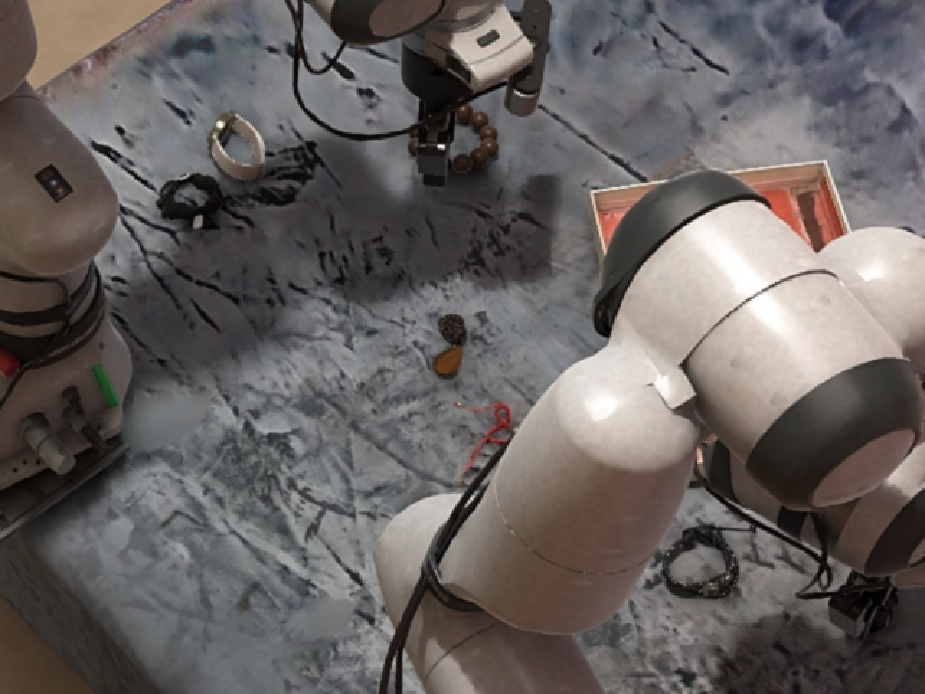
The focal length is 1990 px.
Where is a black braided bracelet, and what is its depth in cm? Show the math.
Position in the image: (713, 586)
Endpoints: (691, 593), (717, 527)
Apparent span = sqrt((717 - 691)**2 + (593 - 527)**2) = 71 px
Real span ~ 6.8 cm
Depth = focal length * real span / apparent span = 1990 * 6.8 / 71 = 190.6 cm
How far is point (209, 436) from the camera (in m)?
1.94
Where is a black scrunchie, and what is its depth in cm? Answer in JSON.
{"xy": [206, 183], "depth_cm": 208.8}
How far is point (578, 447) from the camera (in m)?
1.15
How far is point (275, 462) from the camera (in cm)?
191.9
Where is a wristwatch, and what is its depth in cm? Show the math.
Position in the image: (258, 151)
Endpoints: (214, 125), (263, 174)
Apparent span = sqrt((263 - 214)**2 + (174 - 125)**2) = 69 px
Real span ~ 7.2 cm
Depth = focal length * real span / apparent span = 1990 * 7.2 / 69 = 207.7 cm
